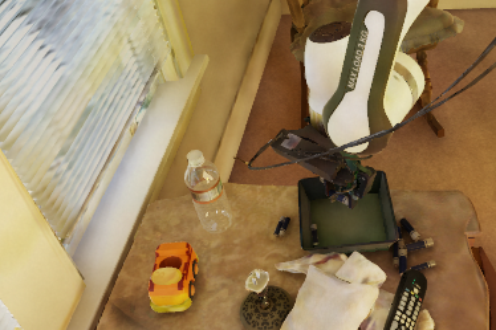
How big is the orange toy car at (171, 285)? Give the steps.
Physical size ≈ 12.0 cm
Opposite edges: (168, 311), (178, 242)
Apparent size = √((178 − 168)² + (311 − 242)²) = 70 px
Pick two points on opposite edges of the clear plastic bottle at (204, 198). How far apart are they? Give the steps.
Physical size ≈ 6.2 cm
Opposite edges: (193, 202), (225, 191)
Apparent size = √((225 − 193)² + (202 − 191)²) = 34 px
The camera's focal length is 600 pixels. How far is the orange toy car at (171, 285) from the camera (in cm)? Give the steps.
Depth = focal length × physical size / apparent size = 600 × 12.0 / 70 = 102.9 cm
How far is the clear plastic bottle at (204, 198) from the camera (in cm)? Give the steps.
Depth = focal length × physical size / apparent size = 600 × 6.2 / 34 = 109.4 cm
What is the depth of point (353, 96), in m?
0.769
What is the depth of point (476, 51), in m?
2.408
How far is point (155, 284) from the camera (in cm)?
104.1
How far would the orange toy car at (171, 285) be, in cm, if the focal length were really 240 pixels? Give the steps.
Depth = focal length × physical size / apparent size = 240 × 12.0 / 70 = 41.1 cm
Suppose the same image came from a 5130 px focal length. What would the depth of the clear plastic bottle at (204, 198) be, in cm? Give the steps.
Depth = focal length × physical size / apparent size = 5130 × 6.2 / 34 = 935.5 cm
